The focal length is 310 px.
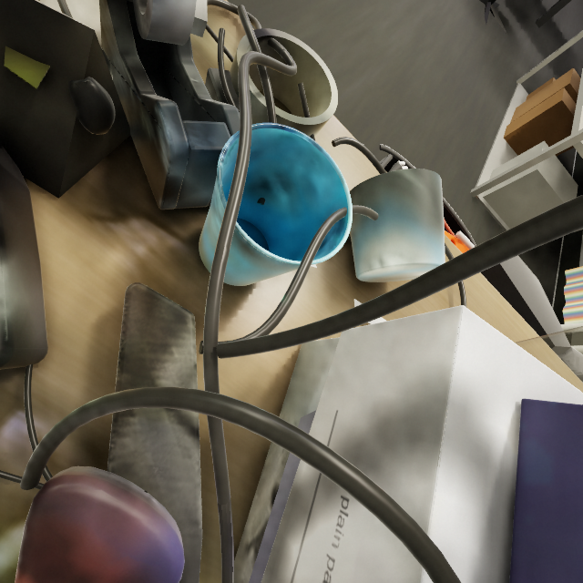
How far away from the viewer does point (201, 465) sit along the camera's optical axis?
0.190 meters

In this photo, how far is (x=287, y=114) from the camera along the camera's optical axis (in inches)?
8.82

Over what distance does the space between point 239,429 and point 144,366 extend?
8.5 cm

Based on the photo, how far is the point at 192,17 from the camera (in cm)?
16.2

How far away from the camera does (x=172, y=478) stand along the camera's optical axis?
0.147 meters

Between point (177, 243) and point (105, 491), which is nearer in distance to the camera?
point (105, 491)

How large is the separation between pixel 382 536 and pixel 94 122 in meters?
0.228

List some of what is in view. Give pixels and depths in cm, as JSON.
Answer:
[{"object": "black computer accessory", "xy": [99, 101], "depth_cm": 16.2}]

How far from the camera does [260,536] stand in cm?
17.3

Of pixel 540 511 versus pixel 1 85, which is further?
pixel 1 85

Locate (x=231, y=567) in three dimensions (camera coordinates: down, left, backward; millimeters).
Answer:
(126, 27, -139)

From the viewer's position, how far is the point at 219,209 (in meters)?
0.149

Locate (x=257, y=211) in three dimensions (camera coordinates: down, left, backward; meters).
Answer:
(-0.060, 0.026, -0.229)

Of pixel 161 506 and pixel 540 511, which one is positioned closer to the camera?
pixel 540 511

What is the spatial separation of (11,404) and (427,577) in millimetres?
197

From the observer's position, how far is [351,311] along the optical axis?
0.095m

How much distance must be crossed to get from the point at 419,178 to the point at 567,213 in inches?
7.44

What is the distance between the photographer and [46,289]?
17.6cm
